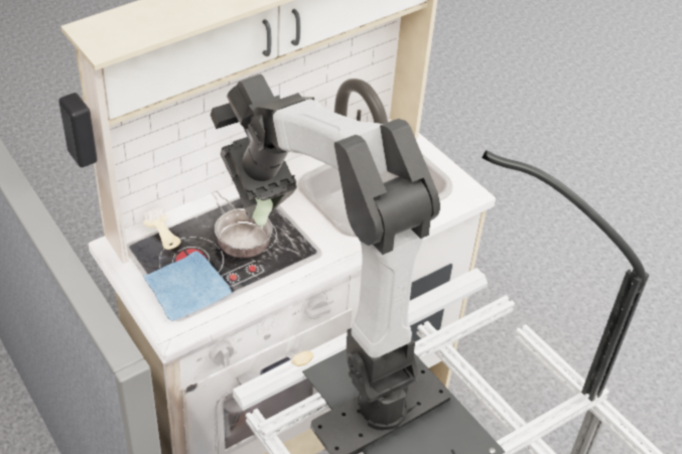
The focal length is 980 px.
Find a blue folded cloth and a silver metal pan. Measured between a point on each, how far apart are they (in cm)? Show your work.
Blue folded cloth: at (177, 282), depth ≈ 158.5 cm
Silver metal pan: at (240, 240), depth ≈ 165.7 cm
Offset across the image ≈ 12.2 cm
Depth offset = 165.7 − 158.5 = 7.2 cm
Total distance = √(offset across the image² + depth offset²) = √(12.2² + 7.2²) = 14.2 cm
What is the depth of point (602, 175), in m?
2.674
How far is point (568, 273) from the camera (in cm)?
242.2
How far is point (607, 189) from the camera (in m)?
2.633
